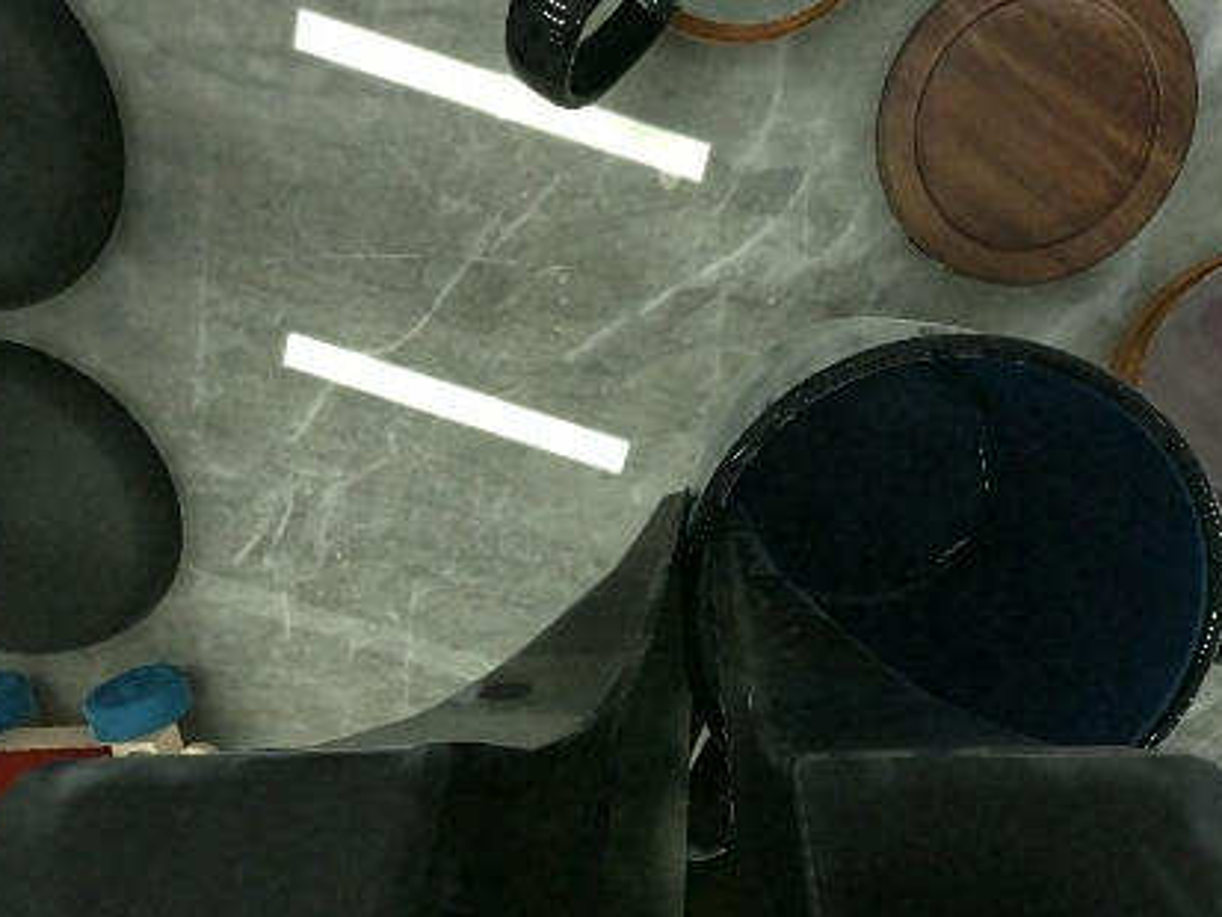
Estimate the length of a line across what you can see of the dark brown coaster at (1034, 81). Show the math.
Physical size ~ 9.0 cm
Opposite edges: (929, 8), (1144, 224)
Size in pixels = sqrt((1144 - 929)**2 + (224 - 8)**2) = 305 px
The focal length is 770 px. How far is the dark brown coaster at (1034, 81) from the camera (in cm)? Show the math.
Depth = focal length * physical size / size in pixels = 770 * 9.0 / 305 = 22.7 cm
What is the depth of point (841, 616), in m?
0.203
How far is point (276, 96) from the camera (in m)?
0.236
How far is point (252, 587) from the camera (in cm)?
28.9
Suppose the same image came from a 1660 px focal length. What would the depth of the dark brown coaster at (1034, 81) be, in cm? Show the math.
Depth = focal length * physical size / size in pixels = 1660 * 9.0 / 305 = 49.0 cm
